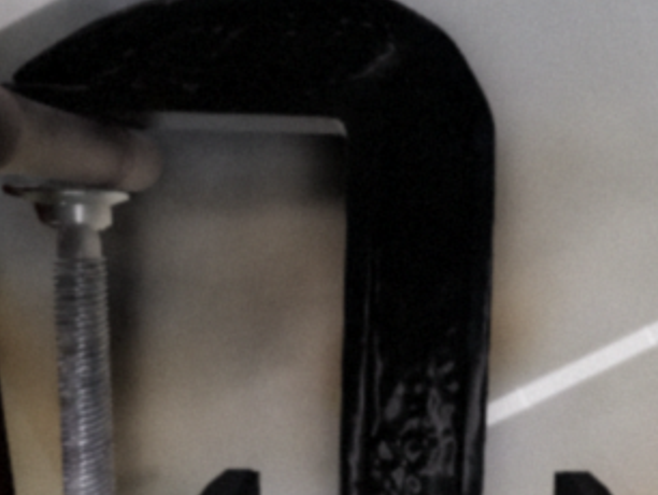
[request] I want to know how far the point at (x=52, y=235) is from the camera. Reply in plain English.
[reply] Roughly 14.9 cm from the viewpoint.
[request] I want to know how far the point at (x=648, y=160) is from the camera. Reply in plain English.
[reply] Roughly 8.1 cm from the viewpoint.
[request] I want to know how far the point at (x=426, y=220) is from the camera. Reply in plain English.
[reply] Roughly 9.6 cm from the viewpoint.
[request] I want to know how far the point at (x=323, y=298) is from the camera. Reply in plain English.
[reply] Roughly 12.1 cm from the viewpoint.
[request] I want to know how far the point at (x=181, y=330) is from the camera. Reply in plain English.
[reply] Roughly 13.8 cm from the viewpoint.
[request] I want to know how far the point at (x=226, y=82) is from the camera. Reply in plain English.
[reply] Roughly 10.7 cm from the viewpoint.
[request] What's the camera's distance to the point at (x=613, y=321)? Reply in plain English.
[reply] About 9.0 cm.
